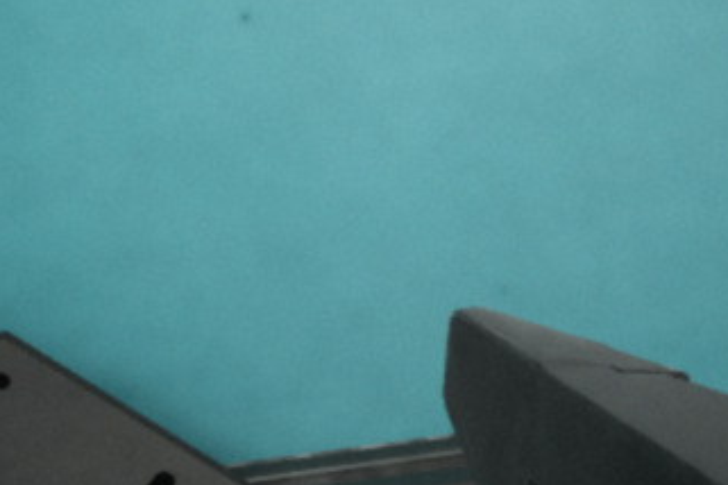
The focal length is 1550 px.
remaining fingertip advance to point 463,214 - 15.6 centimeters
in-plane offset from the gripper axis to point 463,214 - Right 6.6 centimeters, then down 7.6 centimeters
